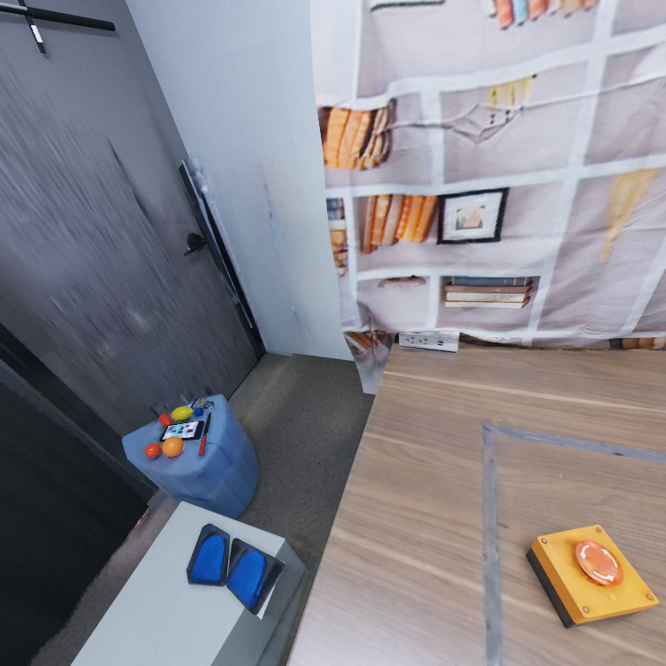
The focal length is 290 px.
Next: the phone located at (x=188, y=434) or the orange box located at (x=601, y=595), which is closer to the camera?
The orange box is closer to the camera.
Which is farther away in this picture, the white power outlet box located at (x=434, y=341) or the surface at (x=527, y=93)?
The white power outlet box located at (x=434, y=341) is farther.
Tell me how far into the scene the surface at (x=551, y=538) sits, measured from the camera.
The camera is 13.3 inches from the surface at (x=551, y=538).
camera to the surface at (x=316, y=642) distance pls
13.7 inches, roughly.
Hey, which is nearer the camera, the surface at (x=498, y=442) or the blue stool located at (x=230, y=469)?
That would be the surface at (x=498, y=442).
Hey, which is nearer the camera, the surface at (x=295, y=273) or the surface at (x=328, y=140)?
Should be the surface at (x=328, y=140).
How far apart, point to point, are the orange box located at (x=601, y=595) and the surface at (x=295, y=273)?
About 64.4 inches, straight-line.
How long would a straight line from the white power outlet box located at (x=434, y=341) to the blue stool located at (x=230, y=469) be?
Estimated: 39.5 inches.
